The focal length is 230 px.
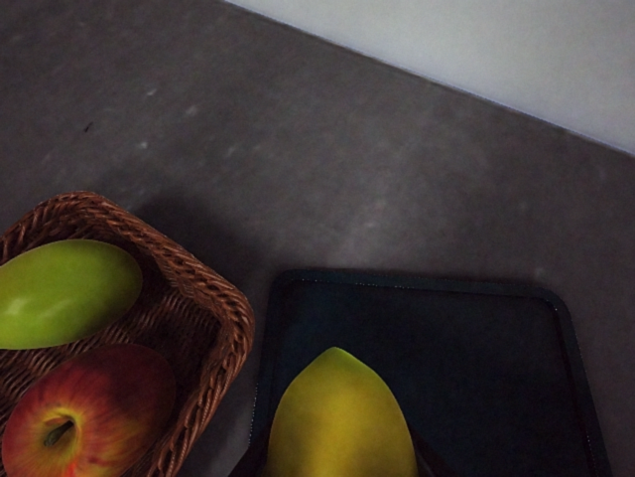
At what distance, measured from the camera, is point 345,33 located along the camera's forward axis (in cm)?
31.4

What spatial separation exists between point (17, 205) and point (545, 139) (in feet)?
1.946

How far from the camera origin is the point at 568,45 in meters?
0.226

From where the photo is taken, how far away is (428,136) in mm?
276

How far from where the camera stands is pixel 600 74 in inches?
9.09

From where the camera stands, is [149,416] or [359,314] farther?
[359,314]

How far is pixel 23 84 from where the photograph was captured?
0.301 metres

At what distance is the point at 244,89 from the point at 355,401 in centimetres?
34.7

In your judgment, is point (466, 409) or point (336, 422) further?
point (466, 409)

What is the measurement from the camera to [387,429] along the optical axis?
0.077m

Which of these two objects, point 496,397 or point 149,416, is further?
point 496,397

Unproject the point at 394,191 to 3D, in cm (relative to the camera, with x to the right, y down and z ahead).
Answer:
(8.4, -5.1, 25.3)

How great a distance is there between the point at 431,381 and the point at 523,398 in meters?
0.073

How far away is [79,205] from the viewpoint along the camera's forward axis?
0.175 metres

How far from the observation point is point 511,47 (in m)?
0.246

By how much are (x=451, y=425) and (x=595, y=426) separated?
108 mm

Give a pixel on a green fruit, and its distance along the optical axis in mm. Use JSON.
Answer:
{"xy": [73, 300], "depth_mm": 146}

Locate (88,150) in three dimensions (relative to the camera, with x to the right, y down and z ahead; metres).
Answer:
(-0.264, -0.101, 0.269)
